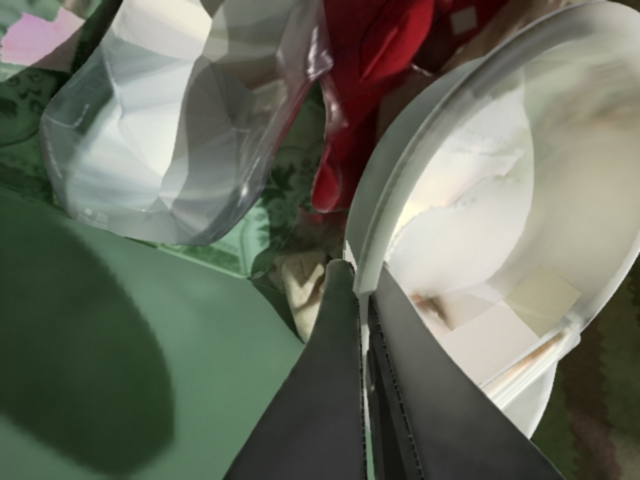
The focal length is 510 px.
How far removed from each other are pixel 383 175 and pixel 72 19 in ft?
1.082

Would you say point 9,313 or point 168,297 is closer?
point 9,313

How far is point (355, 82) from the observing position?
1.379 feet

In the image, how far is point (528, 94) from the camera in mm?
145

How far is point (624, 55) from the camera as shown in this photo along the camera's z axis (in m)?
0.110

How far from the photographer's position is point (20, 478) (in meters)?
0.250

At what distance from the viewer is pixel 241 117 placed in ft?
1.420

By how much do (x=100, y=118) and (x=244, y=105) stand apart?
0.372 ft

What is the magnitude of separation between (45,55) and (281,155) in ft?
0.690

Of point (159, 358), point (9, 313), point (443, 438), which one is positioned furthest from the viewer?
point (159, 358)

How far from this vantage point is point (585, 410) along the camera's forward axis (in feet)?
1.523

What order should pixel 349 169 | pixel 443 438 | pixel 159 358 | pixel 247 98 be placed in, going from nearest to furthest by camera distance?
pixel 443 438 < pixel 159 358 < pixel 247 98 < pixel 349 169

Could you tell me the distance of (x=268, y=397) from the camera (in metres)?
0.439

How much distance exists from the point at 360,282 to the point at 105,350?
1.006 ft

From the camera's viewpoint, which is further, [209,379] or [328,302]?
[209,379]

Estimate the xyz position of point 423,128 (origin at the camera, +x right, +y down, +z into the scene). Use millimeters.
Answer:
(17, -19, 86)

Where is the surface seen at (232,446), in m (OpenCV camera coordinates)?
(-0.063, 0.148, 0.365)

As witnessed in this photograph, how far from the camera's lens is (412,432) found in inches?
2.59

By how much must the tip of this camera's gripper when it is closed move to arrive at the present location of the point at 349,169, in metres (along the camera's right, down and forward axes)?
(0.018, -0.071, 0.336)

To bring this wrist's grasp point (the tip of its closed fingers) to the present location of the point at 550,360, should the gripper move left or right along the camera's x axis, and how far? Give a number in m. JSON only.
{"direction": "right", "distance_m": 0.073}

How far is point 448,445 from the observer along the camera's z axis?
6.3 centimetres

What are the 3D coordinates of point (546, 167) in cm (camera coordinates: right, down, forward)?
(7.8, -2.5, 17.5)

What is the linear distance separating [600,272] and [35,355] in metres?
0.307

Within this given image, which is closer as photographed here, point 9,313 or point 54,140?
point 9,313

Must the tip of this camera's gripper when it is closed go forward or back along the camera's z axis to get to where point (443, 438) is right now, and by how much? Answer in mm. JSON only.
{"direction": "back", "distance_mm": 55}

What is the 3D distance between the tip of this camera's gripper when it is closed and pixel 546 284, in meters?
0.112

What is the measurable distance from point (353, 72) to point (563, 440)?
373 mm
